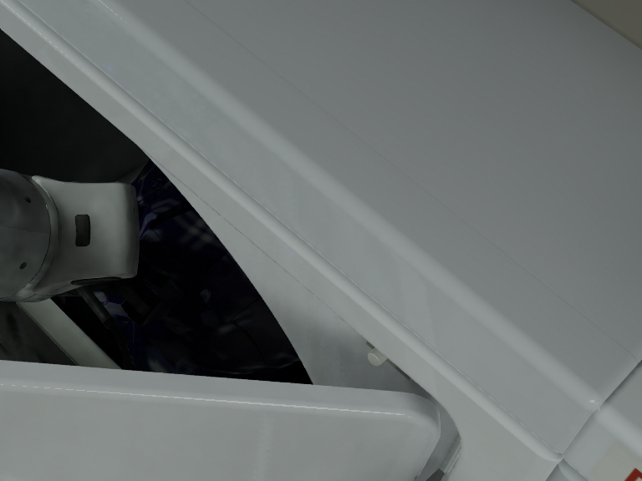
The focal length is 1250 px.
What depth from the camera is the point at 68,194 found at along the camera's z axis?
0.830 meters

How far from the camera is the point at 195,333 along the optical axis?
3.338ft

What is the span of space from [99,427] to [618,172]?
10.78 inches

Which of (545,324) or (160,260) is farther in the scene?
(160,260)

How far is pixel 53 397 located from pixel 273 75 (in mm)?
180

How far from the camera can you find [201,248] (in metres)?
1.059

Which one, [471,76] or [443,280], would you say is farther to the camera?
[471,76]

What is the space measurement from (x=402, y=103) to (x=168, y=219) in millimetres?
516

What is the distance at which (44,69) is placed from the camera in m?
1.233

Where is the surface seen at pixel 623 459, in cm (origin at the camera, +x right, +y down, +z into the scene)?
(12.5, 9.1, 51.8)

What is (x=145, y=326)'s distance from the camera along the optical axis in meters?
1.017

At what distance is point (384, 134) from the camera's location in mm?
582

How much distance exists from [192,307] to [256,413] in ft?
1.506

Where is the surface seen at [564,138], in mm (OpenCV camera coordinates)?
(118, -49, 603)

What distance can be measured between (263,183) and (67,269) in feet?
0.915

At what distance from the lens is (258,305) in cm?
101.6

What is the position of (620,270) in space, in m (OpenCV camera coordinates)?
(0.134, 0.014, 0.558)

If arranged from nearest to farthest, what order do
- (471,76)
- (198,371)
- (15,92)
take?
(471,76) < (198,371) < (15,92)

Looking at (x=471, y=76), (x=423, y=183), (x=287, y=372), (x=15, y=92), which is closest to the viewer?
(x=423, y=183)

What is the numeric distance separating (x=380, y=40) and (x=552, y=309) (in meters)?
0.169

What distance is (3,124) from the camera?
1.216 meters

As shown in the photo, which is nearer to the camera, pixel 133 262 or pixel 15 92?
pixel 133 262

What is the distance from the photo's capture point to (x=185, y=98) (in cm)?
59.5
